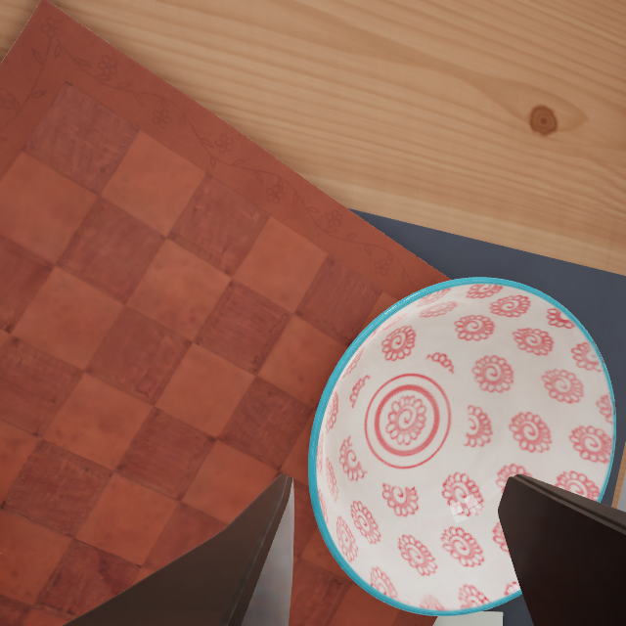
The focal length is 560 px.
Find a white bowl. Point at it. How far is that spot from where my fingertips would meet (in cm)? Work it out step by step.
Where the fingertips would meet: at (398, 491), depth ≈ 10.7 cm
White bowl: at (394, 513), depth ≈ 22.9 cm
Forward = object depth - fingertip depth = 22.9 - 10.7 = 12.2 cm
Right of the fingertips ≈ 1.7 cm
Down from the fingertips ≈ 4.8 cm
Total distance = √(forward² + right² + down²) = √(12.2² + 1.7² + 4.8²) = 13.2 cm
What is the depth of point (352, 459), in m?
0.227
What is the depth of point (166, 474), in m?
0.224
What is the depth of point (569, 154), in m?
0.266
